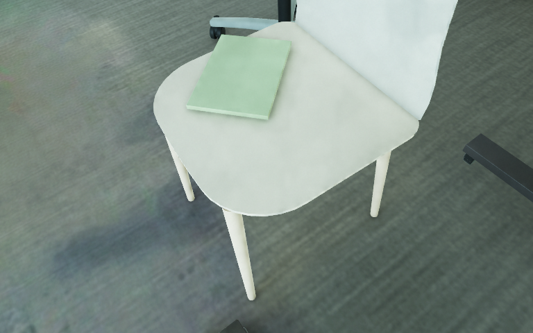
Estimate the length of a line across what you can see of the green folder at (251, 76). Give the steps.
True span ≈ 17.2 cm
Endpoints: (203, 70), (280, 80)
Span in pixels = √((280 - 203)² + (80 - 70)²) = 78 px
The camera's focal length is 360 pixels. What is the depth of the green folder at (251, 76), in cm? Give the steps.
Depth = focal length · true span / span in pixels = 360 · 17.2 / 78 = 79.4 cm
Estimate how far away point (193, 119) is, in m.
0.730
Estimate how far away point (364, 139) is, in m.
0.675
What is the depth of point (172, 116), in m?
0.738
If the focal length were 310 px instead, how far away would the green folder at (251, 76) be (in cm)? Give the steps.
Depth = focal length · true span / span in pixels = 310 · 17.2 / 78 = 68.4 cm
